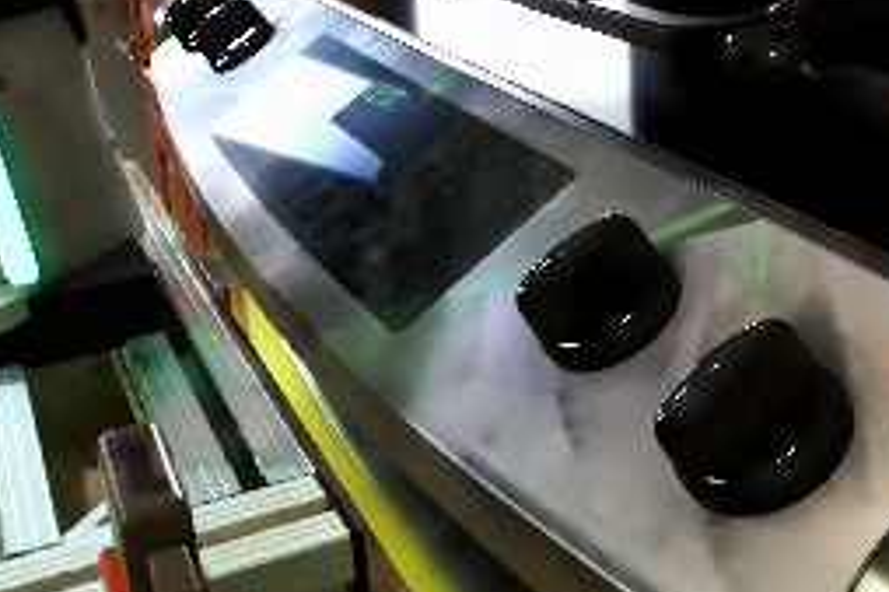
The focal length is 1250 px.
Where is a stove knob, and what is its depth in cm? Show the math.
Pixel: (747, 394)
Edges: (684, 486), (825, 367)
Size in the image = sqrt((825 - 684)^2 + (486 - 367)^2) = 185 px
Actual size: about 4.5 cm
Distance = focal length * actual size / size in the image = 1250 * 4.5 / 185 = 30.4 cm
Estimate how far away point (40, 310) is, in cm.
46.6
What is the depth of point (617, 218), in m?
0.368
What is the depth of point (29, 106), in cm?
47.1
